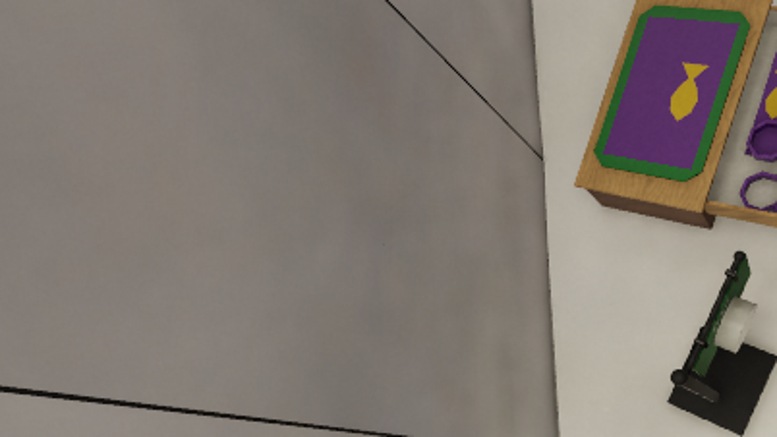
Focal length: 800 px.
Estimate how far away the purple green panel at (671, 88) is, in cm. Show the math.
True size ≈ 20.7 cm
Opposite edges: (644, 173), (699, 7)
Size in the image = sqrt((699 - 644)^2 + (173 - 7)^2) = 175 px
Distance from the camera = focal length * true size / size in the image = 800 * 20.7 / 175 = 94.6 cm
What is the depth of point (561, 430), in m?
1.024
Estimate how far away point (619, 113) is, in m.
0.958
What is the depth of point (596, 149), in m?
0.963
